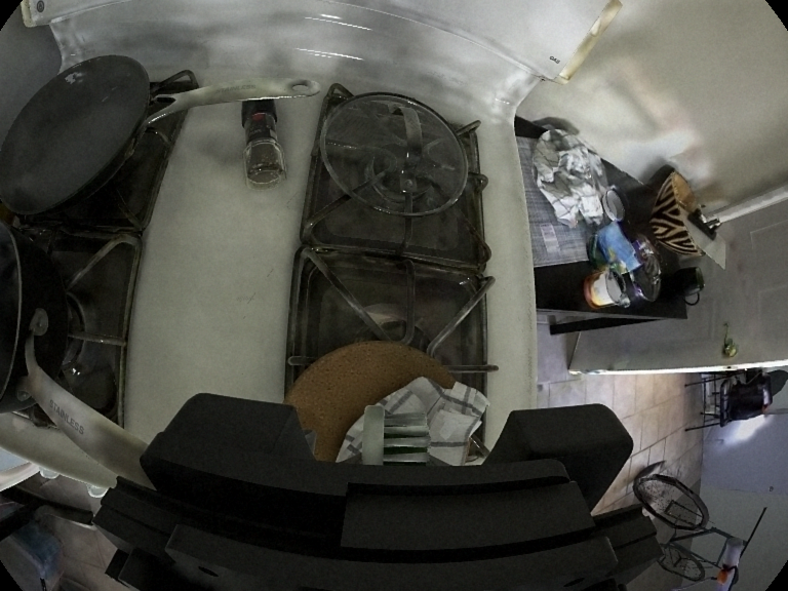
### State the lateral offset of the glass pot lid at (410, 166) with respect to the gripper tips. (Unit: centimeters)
Right: 1.2 cm

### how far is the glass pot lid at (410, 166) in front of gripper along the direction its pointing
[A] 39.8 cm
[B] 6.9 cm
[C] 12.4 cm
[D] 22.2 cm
[D]

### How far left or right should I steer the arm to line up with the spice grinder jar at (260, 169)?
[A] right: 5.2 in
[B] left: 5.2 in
[B]

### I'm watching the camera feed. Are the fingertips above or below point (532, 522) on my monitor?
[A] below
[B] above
[B]

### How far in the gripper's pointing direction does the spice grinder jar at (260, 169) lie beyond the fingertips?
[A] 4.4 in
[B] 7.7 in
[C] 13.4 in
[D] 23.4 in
[B]

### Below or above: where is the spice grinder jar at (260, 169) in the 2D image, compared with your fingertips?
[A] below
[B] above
[B]

